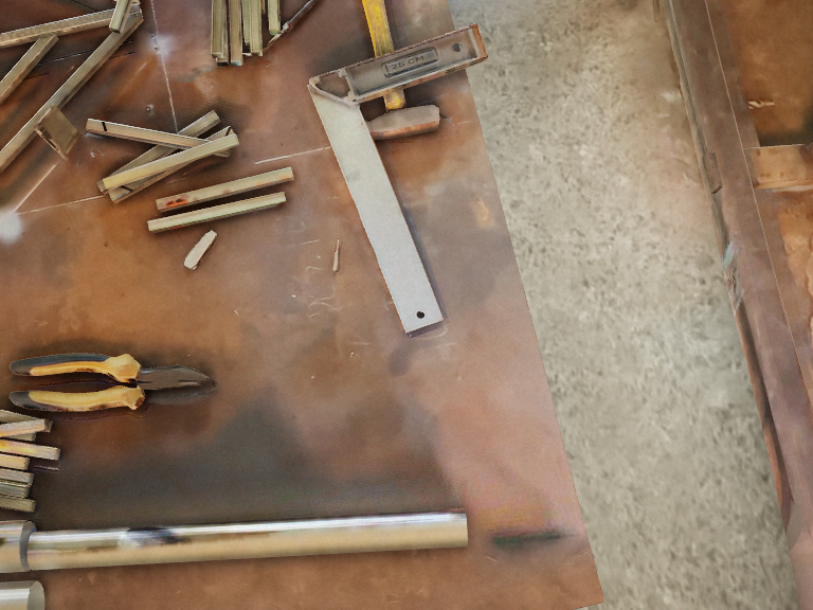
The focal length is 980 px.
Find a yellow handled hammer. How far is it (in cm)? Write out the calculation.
Position in the image: (398, 127)
Endpoints: (398, 91), (407, 135)
Apparent span = √((407 - 398)² + (135 - 91)²) = 45 px
Physical span ≈ 4.9 cm
Distance = focal length × physical span / apparent span = 980 × 4.9 / 45 = 106.7 cm
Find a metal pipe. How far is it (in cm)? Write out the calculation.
Position in the image: (220, 542)
Endpoints: (27, 551), (466, 527)
Apparent span = √((466 - 27)² + (551 - 527)²) = 440 px
Physical span ≈ 44.0 cm
Distance = focal length × physical span / apparent span = 980 × 44.0 / 440 = 98.0 cm
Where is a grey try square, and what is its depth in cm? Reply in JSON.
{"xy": [375, 209], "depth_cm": 105.9}
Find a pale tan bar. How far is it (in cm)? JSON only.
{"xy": [214, 47], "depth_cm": 108.3}
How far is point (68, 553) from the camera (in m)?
0.98
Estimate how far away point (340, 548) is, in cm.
98.6
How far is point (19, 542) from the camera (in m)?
0.96
